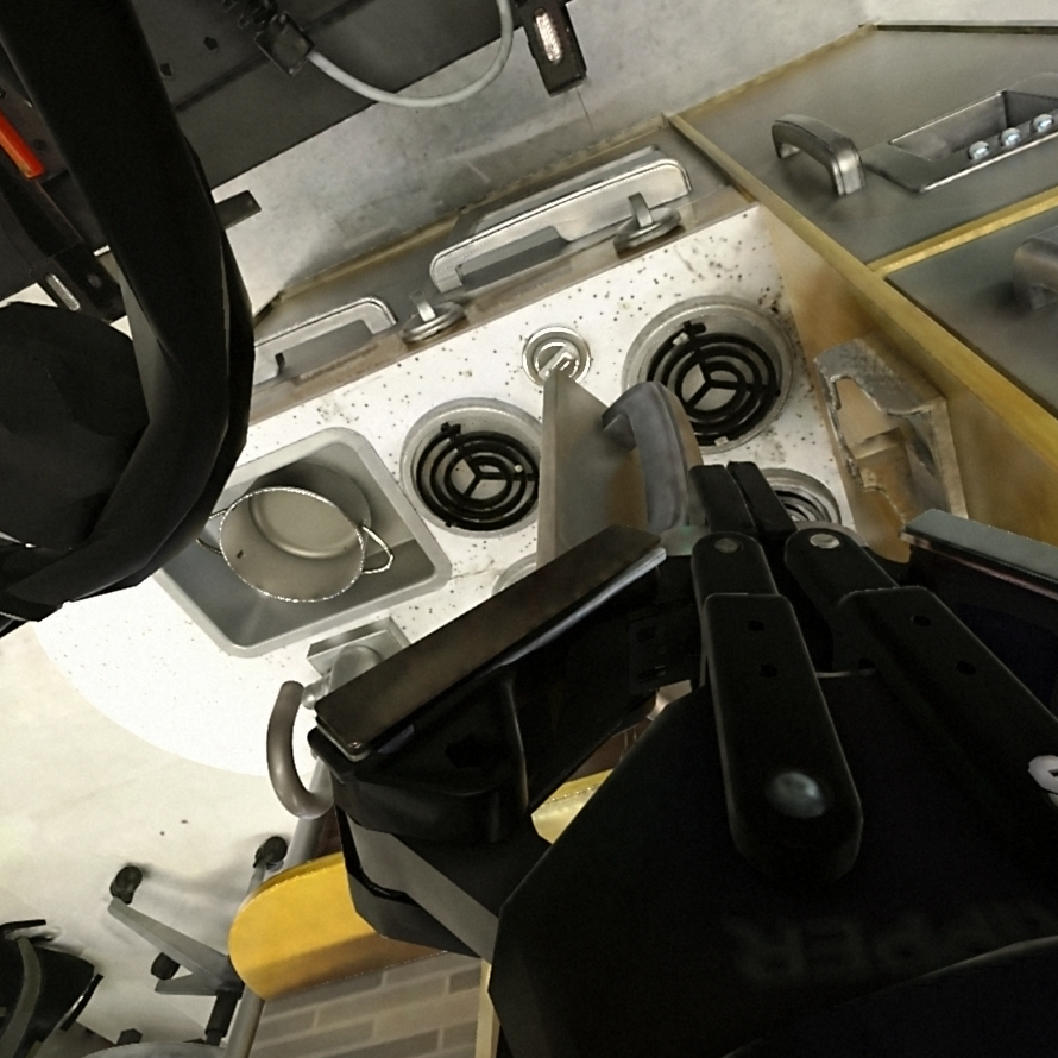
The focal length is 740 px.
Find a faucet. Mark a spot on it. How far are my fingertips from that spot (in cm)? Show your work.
Where the fingertips would meet: at (723, 498), depth ≈ 17.0 cm
Faucet: at (283, 712), depth ≈ 55.7 cm
Ahead = object depth - fingertip depth = 55.7 - 17.0 = 38.7 cm
Right of the fingertips ≈ -25.3 cm
Down from the fingertips ≈ 17.9 cm
Straight-line distance = sqrt(ahead^2 + right^2 + down^2) = sqrt(38.7^2 + (-25.3)^2 + 17.9^2) = 49.6 cm
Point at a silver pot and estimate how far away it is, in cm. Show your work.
Position in the image: (277, 517)
Opposite edges: (233, 570), (365, 500)
Size in the image = sqrt((365 - 233)^2 + (570 - 500)^2) = 149 px
Physical size ≈ 13.5 cm
Distance = focal length * physical size / size in the image = 740 * 13.5 / 149 = 67.0 cm
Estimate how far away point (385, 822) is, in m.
0.08
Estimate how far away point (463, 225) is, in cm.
93.6
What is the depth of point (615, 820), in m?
0.08
